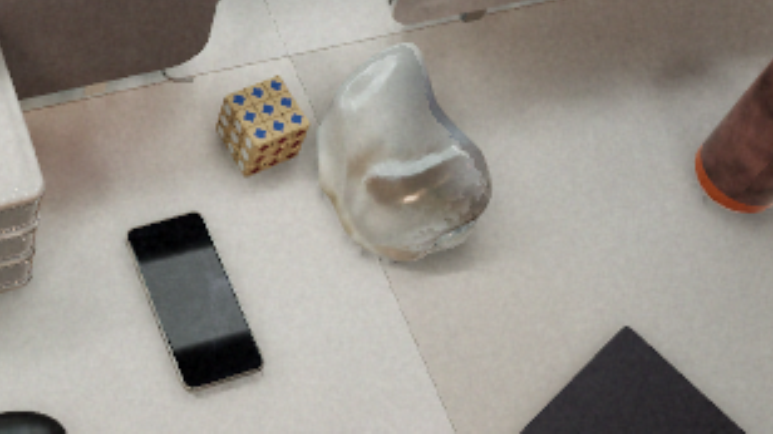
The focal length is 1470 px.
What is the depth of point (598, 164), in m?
1.42
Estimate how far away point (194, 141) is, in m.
1.36
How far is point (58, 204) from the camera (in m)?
1.31
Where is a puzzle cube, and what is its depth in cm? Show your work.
Pixel: (242, 124)
Endpoints: (226, 147), (298, 103)
Apparent span = sqrt((298 - 226)^2 + (147 - 103)^2) = 84 px
Physical span: about 8.0 cm
Depth = focal length * physical span / apparent span = 1470 * 8.0 / 84 = 140.0 cm
